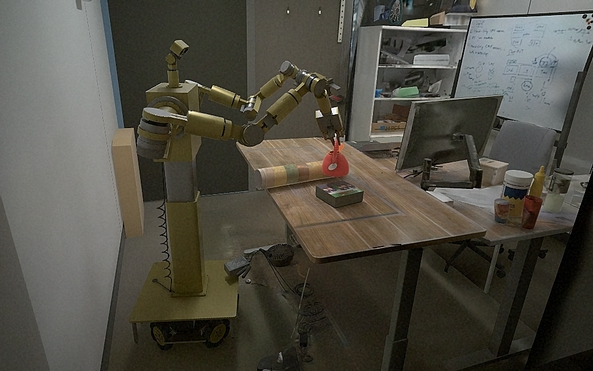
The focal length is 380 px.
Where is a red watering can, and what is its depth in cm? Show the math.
Location: (337, 164)
Endpoints: (335, 140), (335, 176)
Size in the image = 176 - 140 = 36 px
Real size ≈ 16.1 cm
Depth = focal length * real size / size in the image = 380 * 16.1 / 36 = 169.9 cm
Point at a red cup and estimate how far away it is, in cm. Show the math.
Location: (535, 202)
Endpoints: (524, 227), (534, 195)
Size in the image = sqrt((534 - 524)^2 + (227 - 195)^2) = 34 px
Real size ≈ 14.5 cm
Depth = focal length * real size / size in the image = 380 * 14.5 / 34 = 162.1 cm
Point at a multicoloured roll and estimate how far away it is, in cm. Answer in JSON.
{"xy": [285, 177], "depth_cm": 179.6}
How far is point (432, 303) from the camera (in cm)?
242.1
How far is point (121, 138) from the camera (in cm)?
286.9
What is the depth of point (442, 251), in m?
3.013
